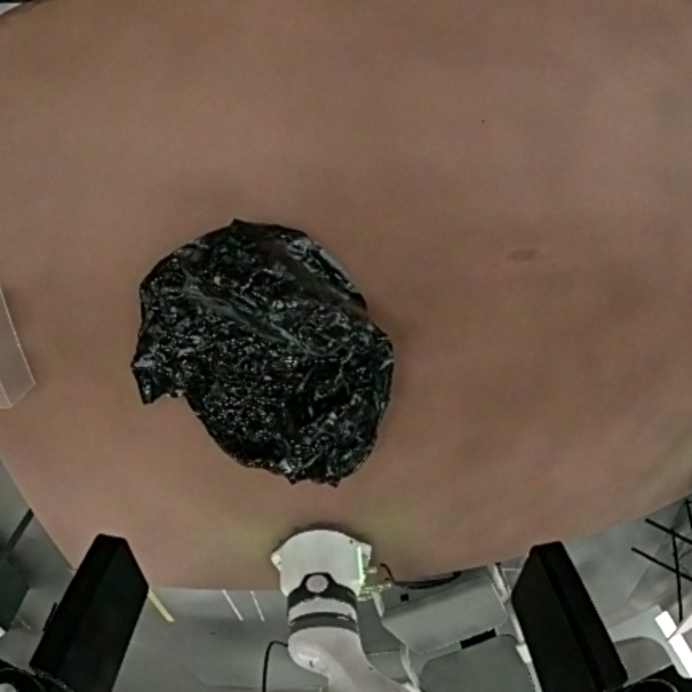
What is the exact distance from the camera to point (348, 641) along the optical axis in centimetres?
52.0

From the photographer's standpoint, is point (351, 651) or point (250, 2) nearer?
point (250, 2)

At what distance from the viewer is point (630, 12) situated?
386 mm

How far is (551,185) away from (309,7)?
398 millimetres

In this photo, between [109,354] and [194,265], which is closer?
[194,265]

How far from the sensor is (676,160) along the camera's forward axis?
1.605 feet

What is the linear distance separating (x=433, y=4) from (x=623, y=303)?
0.540 metres

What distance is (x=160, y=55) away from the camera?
0.397m

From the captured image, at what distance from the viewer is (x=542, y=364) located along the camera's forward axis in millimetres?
618

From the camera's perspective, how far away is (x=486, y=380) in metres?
0.621

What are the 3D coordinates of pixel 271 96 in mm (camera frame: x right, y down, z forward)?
(-90, -299, 436)

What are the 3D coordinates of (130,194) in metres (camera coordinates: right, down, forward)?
(-0.281, -0.193, 0.469)

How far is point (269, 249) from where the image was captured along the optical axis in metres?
0.451

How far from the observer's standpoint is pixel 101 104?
0.414m

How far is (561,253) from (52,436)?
901 millimetres

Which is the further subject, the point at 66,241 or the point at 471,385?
the point at 471,385

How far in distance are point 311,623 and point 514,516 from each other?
1.516ft
